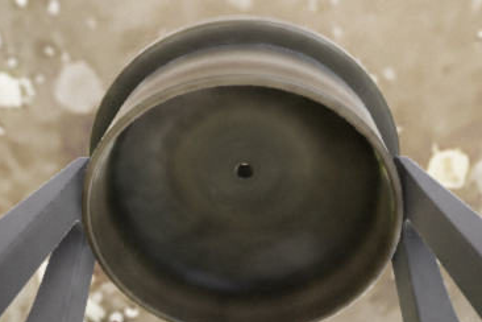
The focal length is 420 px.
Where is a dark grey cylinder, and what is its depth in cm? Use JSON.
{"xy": [190, 269], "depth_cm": 12.2}
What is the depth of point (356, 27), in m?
0.173
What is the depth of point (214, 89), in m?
0.103
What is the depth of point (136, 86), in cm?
10.0
